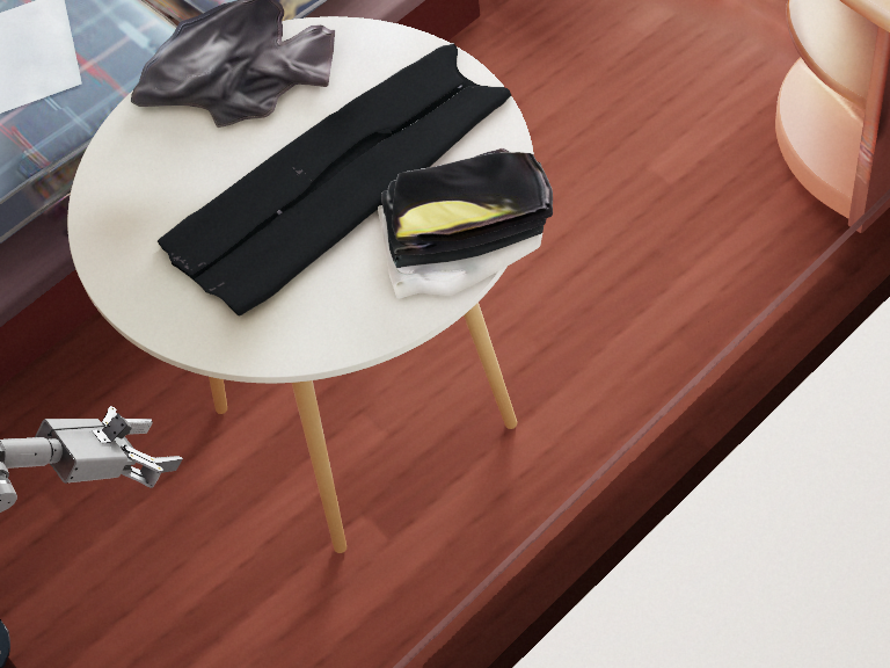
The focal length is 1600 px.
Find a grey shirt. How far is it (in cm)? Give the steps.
Location: (250, 59)
Endpoints: (146, 63), (331, 63)
Apparent span = 331 − 146 = 185 px
True span ≈ 33.5 cm
Depth = focal length × true span ÷ apparent span = 1600 × 33.5 ÷ 185 = 289.7 cm
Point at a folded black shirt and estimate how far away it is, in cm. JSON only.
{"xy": [403, 247], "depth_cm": 254.4}
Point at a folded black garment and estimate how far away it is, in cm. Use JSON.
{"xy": [523, 236], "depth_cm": 256.4}
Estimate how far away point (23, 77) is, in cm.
324.6
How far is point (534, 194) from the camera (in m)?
2.547
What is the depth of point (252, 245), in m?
2.662
